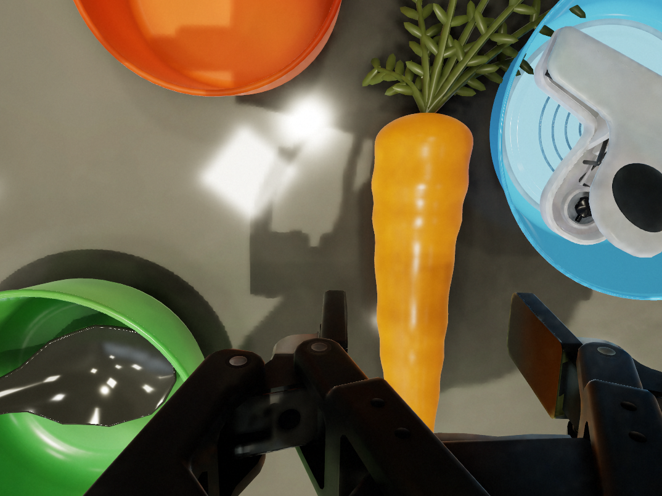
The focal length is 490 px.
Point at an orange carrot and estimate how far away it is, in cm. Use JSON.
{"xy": [417, 158], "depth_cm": 17.1}
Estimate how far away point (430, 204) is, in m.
0.171
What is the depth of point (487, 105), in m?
0.207
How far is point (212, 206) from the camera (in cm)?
21.3
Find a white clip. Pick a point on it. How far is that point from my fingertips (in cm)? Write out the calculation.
Where the fingertips would meet: pixel (424, 314), depth ≈ 16.8 cm
White clip: pixel (628, 180), depth ≈ 16.2 cm
Ahead = object depth − fingertip depth = 16.2 − 16.8 = -0.6 cm
Right of the fingertips ≈ 6.6 cm
Down from the fingertips ≈ -4.5 cm
Straight-line distance = √(ahead² + right² + down²) = √((-0.6)² + 6.6² + (-4.5)²) = 8.0 cm
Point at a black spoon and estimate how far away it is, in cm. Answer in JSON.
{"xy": [75, 389], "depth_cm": 20.8}
